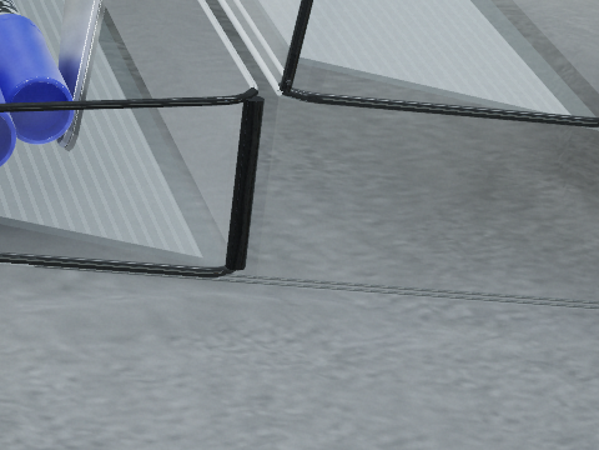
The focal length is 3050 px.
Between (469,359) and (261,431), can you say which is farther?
(469,359)

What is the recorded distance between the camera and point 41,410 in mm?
562

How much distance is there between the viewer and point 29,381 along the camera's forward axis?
1.879ft

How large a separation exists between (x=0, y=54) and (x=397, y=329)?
11.7 centimetres

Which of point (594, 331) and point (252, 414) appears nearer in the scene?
point (252, 414)

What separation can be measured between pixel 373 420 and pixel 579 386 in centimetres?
5.5

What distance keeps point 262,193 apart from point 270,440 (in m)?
0.137

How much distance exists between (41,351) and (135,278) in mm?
52

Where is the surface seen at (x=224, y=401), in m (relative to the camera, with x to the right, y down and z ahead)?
(-0.014, 0.034, 0.579)

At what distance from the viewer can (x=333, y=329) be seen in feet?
2.043

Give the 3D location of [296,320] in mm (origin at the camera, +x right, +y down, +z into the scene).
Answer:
(-1, 19, 622)

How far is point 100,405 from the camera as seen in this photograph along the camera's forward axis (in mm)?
568

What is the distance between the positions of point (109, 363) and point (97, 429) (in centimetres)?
3.1

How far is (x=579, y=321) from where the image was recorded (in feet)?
2.131

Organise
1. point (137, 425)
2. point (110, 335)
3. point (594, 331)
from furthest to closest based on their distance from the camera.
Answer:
point (594, 331), point (110, 335), point (137, 425)

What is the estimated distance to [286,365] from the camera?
0.602m

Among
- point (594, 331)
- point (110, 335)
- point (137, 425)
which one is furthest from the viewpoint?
point (594, 331)

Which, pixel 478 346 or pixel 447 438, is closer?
pixel 447 438

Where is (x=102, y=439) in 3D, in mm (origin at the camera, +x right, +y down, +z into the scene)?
(-36, 39, 554)

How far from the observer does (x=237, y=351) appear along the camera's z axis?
23.80 inches

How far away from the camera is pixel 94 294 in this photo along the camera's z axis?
62.1 centimetres

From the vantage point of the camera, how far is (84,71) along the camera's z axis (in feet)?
2.251

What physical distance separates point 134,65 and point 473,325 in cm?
16.6
